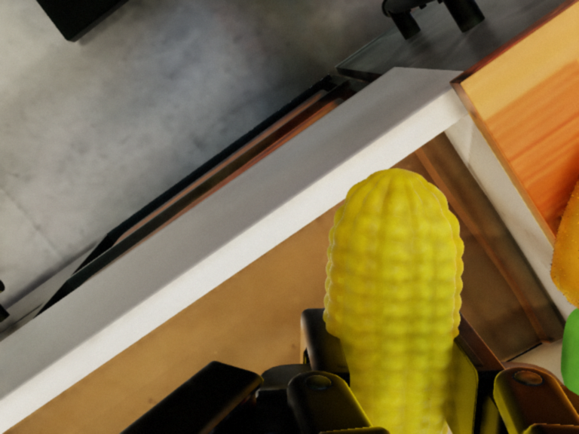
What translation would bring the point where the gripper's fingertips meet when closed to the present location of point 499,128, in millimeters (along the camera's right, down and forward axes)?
(49, -63, 53)

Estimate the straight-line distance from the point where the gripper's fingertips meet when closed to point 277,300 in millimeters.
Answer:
162

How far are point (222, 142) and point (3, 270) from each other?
1.043 ft

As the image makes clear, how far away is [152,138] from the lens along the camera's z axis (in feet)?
2.55

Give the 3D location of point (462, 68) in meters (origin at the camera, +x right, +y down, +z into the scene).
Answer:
(0.078, -0.067, 0.291)

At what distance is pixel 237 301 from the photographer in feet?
1.07

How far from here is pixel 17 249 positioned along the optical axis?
80.1cm

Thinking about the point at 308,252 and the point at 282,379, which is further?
the point at 308,252

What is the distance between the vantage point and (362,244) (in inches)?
5.37

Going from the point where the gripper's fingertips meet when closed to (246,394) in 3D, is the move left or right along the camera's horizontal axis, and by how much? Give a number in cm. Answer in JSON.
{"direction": "left", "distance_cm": 3.1}

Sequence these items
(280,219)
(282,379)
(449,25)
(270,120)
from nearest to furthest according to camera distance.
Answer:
(282,379) → (280,219) → (449,25) → (270,120)

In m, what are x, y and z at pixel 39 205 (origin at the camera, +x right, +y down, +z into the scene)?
(-0.305, -0.014, 0.789)

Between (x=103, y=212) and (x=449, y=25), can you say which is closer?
(x=449, y=25)

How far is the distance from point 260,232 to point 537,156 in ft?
0.34

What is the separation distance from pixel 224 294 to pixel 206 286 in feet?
0.26

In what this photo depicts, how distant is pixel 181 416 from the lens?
0.338 ft

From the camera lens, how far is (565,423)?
10.9 cm

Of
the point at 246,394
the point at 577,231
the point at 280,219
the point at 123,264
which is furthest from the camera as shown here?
the point at 123,264

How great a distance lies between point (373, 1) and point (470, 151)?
521 mm

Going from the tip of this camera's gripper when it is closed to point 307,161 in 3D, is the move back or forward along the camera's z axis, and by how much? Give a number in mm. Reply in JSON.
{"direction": "forward", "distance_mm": 116}

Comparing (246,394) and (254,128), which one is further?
(254,128)

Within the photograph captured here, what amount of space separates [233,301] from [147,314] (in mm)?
82

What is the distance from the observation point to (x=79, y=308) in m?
0.33

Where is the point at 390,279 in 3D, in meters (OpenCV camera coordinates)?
(0.021, 0.013, 0.135)

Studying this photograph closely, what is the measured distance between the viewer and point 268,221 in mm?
241

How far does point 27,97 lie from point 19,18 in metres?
0.09

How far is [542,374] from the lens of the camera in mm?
126
